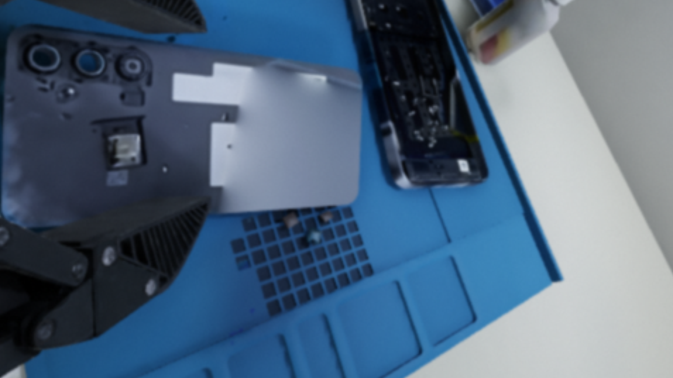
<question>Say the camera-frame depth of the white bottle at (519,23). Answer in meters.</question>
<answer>About 0.309 meters.</answer>
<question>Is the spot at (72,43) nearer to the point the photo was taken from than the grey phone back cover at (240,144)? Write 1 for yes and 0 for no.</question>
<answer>1</answer>
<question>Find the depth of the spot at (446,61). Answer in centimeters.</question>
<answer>About 32.1 centimeters.</answer>
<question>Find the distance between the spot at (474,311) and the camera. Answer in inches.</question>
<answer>About 10.6 inches.</answer>
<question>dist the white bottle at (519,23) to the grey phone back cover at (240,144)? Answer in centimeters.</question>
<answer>About 22.9 centimeters.</answer>
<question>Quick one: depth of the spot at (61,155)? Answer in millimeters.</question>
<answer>About 171 millimeters.</answer>
